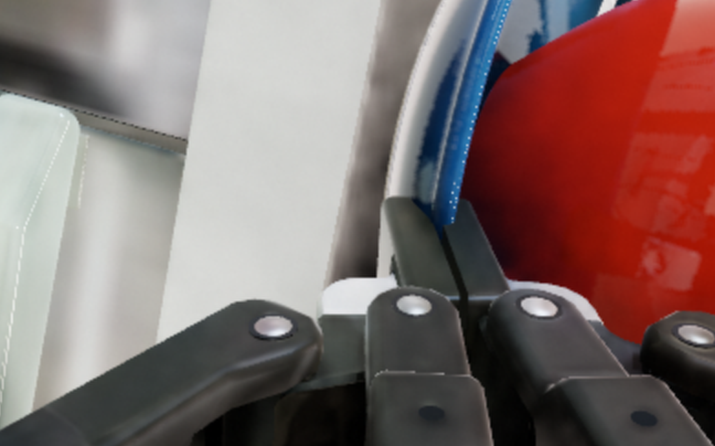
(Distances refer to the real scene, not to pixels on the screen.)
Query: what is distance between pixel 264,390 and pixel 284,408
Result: 5 millimeters.
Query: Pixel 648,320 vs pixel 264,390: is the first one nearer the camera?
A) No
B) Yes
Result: A) No
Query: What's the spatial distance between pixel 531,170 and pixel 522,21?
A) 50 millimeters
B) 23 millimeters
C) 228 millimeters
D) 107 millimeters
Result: A) 50 millimeters
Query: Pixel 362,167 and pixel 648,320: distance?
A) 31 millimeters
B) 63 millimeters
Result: B) 63 millimeters
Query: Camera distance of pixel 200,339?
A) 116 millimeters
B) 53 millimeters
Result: A) 116 millimeters
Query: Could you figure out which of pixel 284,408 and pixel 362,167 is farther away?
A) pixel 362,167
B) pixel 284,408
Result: A) pixel 362,167
